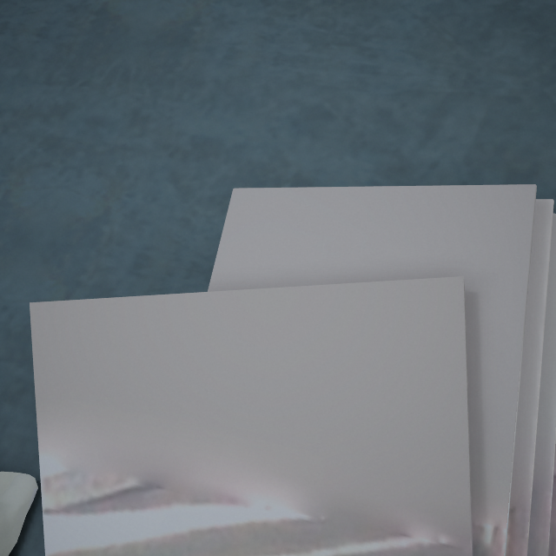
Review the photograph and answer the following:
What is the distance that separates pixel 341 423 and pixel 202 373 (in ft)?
0.180

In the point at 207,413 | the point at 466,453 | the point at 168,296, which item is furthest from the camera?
the point at 168,296

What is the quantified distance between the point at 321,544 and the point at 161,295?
0.116 meters

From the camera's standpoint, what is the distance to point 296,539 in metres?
0.363

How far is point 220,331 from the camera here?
41.0 cm

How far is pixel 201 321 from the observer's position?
41.3cm

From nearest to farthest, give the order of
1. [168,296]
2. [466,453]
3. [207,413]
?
[466,453] < [207,413] < [168,296]

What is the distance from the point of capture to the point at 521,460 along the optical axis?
38.3cm

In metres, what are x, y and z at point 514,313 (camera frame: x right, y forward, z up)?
(0.084, 0.402, -0.013)

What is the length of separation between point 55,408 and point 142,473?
0.044 m

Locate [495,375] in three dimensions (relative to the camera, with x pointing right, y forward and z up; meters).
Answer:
(0.075, 0.390, -0.034)

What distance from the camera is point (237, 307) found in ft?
1.357

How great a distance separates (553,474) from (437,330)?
0.067 m

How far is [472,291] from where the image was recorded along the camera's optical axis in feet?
1.344

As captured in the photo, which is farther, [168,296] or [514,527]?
[168,296]

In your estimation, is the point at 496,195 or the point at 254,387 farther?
the point at 496,195

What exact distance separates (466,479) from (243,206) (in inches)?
5.83

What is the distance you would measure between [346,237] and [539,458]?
10.9 centimetres

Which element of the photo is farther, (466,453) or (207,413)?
(207,413)

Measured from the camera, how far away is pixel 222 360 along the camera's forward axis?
1.322ft

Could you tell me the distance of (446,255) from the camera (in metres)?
0.420

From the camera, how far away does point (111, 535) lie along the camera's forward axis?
0.376m

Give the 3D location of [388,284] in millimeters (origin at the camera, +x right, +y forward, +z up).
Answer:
(40, 407, -2)
